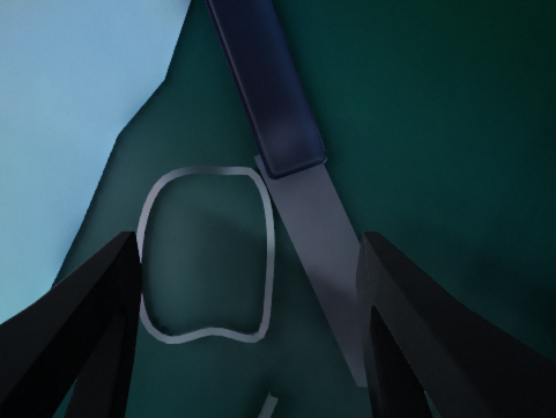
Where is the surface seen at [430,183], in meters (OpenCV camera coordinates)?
(0.039, -0.007, 0.145)

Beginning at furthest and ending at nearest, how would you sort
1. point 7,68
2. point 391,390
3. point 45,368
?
point 7,68
point 391,390
point 45,368

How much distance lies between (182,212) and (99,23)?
0.05m

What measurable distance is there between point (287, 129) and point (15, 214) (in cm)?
7.2

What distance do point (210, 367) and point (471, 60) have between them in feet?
0.34

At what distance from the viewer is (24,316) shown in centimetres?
7.4

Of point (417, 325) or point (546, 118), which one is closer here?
point (417, 325)

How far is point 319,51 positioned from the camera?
0.461 ft

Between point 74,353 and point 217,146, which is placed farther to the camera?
point 217,146

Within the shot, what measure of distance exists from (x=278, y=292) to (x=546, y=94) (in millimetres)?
85

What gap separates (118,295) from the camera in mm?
96

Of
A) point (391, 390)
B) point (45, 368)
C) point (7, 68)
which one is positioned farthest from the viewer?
point (7, 68)

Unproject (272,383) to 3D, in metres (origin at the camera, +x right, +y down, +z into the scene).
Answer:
(-0.002, 0.046, 0.148)

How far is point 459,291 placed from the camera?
14.8 centimetres

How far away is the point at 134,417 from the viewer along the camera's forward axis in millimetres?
147

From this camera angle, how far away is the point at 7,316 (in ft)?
0.46

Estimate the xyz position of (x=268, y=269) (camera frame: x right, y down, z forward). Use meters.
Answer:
(-0.002, 0.015, 0.142)

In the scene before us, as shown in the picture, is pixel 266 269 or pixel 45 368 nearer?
pixel 45 368

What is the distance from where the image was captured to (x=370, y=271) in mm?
105

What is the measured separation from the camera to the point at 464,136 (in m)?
0.14

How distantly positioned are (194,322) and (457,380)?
0.09 m

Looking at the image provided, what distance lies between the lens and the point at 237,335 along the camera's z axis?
14.4 cm
